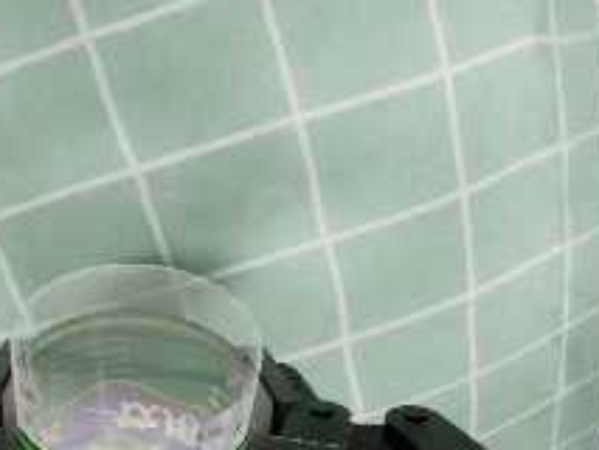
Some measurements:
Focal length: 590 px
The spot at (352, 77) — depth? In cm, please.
16.1 cm.
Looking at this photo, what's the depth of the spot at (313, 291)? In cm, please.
18.4 cm.
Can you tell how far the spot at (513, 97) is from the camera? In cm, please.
17.9 cm.
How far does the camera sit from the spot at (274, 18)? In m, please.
0.149 m.
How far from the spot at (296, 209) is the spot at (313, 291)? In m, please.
0.028 m.
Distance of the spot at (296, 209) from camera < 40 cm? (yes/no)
Yes.
